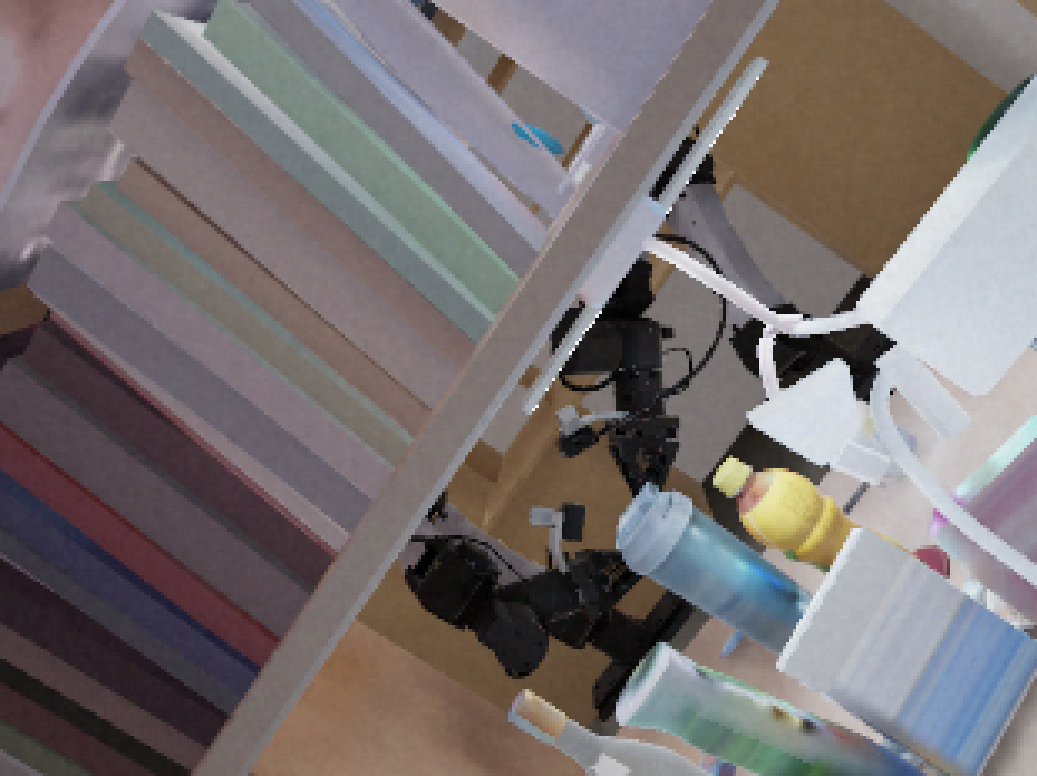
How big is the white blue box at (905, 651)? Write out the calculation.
Actual size: about 16.7 cm
Endpoints: (816, 593), (1010, 719)
Size in the image = sqrt((1010 - 816)^2 + (719 - 593)^2) = 231 px
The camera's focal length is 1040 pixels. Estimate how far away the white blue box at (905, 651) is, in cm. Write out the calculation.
Distance from the camera = focal length * actual size / size in the image = 1040 * 16.7 / 231 = 75.2 cm
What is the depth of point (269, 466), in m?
0.647
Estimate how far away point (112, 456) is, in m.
0.656
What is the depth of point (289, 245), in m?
0.621
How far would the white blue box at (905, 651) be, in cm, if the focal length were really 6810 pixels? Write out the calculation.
Distance from the camera = focal length * actual size / size in the image = 6810 * 16.7 / 231 = 492.3 cm
